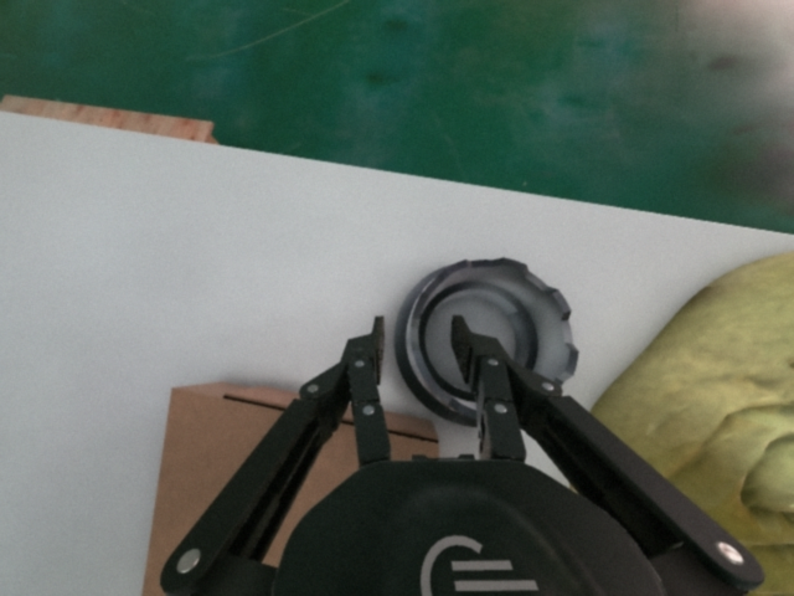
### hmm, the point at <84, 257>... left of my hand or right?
left

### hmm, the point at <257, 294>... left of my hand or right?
left

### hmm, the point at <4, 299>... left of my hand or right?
left

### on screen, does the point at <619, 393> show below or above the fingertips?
below

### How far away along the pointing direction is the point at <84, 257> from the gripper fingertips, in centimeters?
9.9

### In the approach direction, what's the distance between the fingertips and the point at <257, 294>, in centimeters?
7.2

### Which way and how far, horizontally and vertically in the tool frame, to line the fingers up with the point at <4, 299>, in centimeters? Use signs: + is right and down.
(-36.2, 1.4)

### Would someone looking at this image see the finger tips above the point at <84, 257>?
no

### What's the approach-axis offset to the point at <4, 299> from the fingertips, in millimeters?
79

